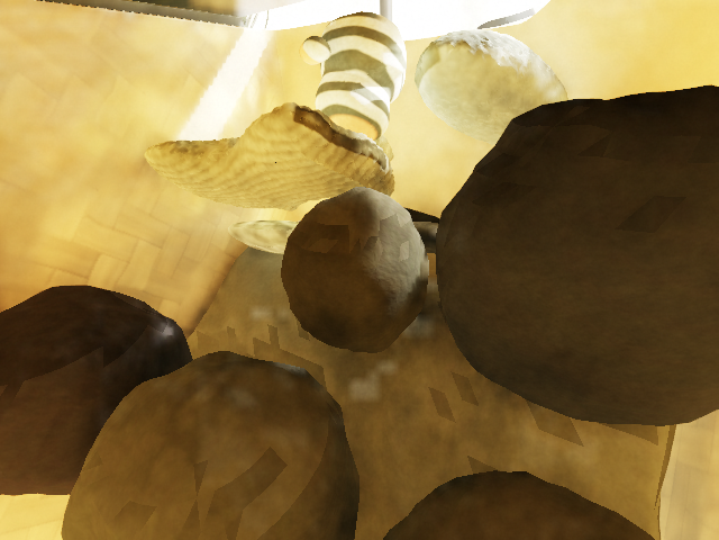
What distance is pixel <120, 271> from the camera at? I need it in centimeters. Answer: 21.9cm
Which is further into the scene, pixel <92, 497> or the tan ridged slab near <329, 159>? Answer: the tan ridged slab near <329, 159>
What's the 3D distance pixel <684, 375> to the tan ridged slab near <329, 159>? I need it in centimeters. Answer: 14.1cm
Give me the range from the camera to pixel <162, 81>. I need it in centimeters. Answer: 21.9cm
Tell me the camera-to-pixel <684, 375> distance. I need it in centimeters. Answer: 8.2cm
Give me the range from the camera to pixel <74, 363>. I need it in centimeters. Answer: 12.7cm
